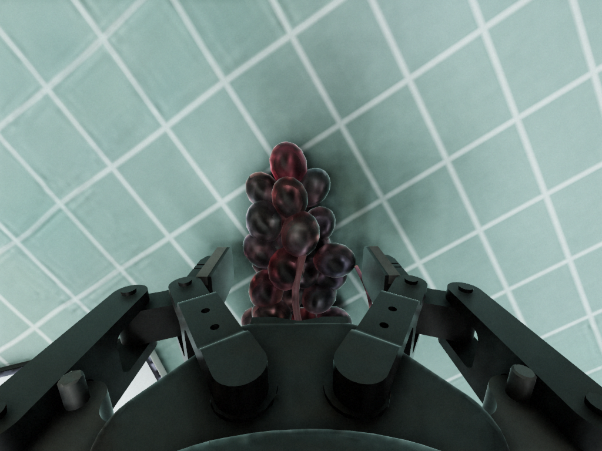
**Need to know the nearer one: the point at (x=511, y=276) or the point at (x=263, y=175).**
Pretty sure it's the point at (x=263, y=175).

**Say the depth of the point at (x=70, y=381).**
0.06 meters.

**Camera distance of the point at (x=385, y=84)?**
It's roughly 0.14 meters from the lens.

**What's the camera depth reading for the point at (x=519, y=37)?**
Around 0.13 meters.

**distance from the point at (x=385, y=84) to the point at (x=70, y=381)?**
The distance is about 0.16 meters.

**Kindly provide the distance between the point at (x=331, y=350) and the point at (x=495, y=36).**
Roughly 0.16 meters in a straight line.

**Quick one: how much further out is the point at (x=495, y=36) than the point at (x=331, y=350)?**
I'd say 0.06 meters.

